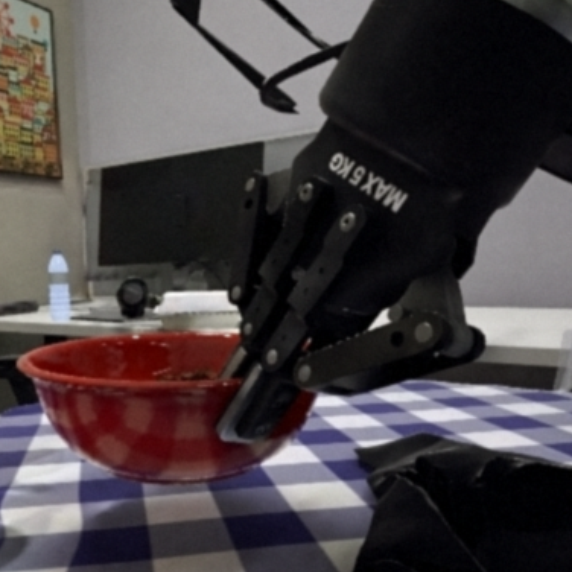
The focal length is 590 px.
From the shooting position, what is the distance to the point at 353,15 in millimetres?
1887

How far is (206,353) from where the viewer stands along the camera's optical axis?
380 mm

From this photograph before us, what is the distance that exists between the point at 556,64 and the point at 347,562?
22.1cm

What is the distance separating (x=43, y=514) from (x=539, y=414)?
442 millimetres

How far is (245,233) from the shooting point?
0.255 metres

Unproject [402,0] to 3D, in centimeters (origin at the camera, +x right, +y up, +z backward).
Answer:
(3.2, 8.2, -18.8)

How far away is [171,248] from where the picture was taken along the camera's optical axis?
77.42 inches

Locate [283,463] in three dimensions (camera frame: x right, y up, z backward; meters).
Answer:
(-0.004, -0.129, -0.424)

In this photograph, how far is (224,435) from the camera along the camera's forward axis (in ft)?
0.780

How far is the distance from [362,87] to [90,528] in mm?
262

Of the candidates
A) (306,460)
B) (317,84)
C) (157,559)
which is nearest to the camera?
(157,559)

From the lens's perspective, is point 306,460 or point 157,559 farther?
point 306,460

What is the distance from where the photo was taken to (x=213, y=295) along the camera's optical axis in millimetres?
1276

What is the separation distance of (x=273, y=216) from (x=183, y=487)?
0.682 ft

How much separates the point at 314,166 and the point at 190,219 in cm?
174.9

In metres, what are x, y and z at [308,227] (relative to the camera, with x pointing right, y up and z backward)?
(0.006, 0.020, -0.223)

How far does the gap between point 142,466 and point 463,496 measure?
15.5cm

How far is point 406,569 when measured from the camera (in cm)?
21.8

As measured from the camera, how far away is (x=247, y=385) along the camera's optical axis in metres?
0.233

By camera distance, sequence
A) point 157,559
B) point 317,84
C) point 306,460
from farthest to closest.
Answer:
point 317,84 > point 306,460 > point 157,559

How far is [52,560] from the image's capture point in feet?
0.891
